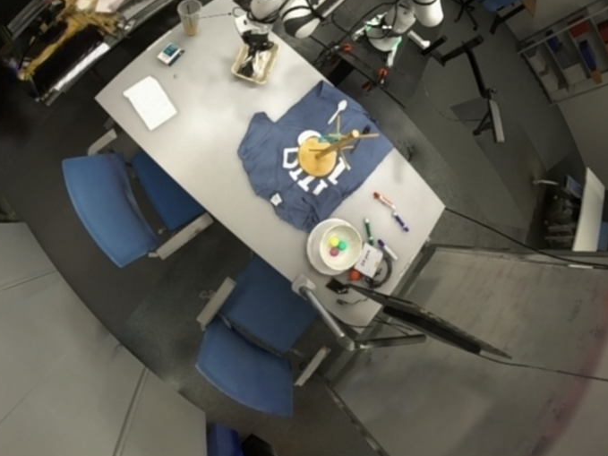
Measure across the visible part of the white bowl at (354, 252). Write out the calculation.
Real size: about 18.0 cm
Edges: (340, 223), (340, 269)
Size in the image = 269 - 223 = 46 px
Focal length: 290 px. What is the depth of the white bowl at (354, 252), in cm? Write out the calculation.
Depth = focal length * real size / size in the image = 290 * 18.0 / 46 = 113.5 cm
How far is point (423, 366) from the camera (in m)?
1.266
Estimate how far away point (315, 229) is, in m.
1.112
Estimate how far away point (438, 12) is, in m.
0.822
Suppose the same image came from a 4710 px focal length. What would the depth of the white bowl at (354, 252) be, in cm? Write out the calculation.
Depth = focal length * real size / size in the image = 4710 * 18.0 / 46 = 1843.0 cm
